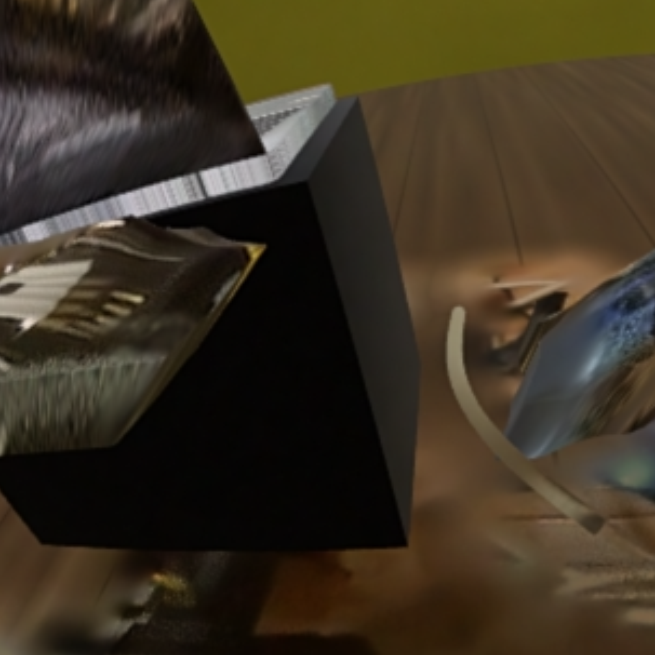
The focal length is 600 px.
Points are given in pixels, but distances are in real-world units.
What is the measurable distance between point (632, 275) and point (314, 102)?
240 millimetres

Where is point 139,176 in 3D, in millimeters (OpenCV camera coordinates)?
(-92, -76, 281)

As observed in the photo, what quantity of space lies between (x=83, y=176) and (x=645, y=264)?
13.55 inches

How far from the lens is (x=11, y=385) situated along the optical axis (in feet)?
0.712

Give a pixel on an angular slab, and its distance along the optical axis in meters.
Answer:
(109, 292), 0.243 meters

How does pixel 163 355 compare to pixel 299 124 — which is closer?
pixel 163 355

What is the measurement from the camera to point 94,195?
291 millimetres

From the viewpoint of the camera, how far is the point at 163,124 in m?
0.255

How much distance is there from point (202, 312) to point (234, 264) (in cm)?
2.6

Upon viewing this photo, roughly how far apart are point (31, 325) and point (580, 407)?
0.321 metres

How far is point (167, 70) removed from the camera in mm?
232

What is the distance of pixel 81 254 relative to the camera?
0.268 meters

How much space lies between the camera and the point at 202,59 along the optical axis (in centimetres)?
22.8

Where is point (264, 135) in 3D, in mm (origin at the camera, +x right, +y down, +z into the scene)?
(-34, -107, 318)

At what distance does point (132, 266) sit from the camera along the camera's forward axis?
256 millimetres

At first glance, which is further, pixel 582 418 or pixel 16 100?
pixel 582 418

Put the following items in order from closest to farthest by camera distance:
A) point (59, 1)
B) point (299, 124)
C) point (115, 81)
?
1. point (59, 1)
2. point (115, 81)
3. point (299, 124)

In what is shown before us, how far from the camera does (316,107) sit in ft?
1.266
